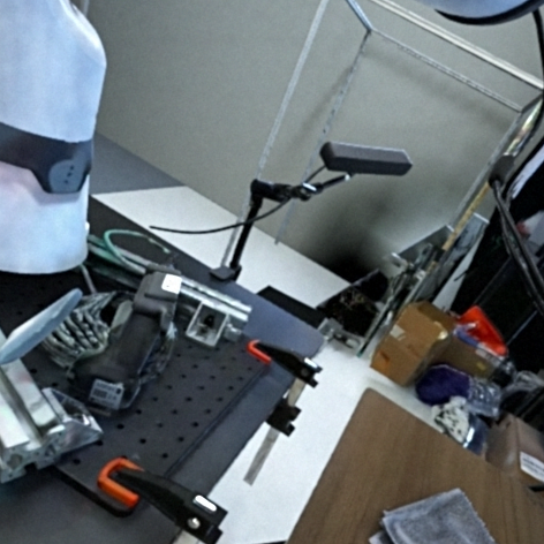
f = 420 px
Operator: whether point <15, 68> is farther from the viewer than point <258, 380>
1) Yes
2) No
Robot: 2
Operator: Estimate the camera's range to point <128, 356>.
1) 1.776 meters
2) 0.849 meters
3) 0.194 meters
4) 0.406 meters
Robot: 4
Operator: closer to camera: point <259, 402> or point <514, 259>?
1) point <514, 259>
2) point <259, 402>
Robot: 1
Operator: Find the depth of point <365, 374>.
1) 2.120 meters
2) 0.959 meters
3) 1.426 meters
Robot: 1
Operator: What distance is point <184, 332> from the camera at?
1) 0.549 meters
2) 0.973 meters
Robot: 1
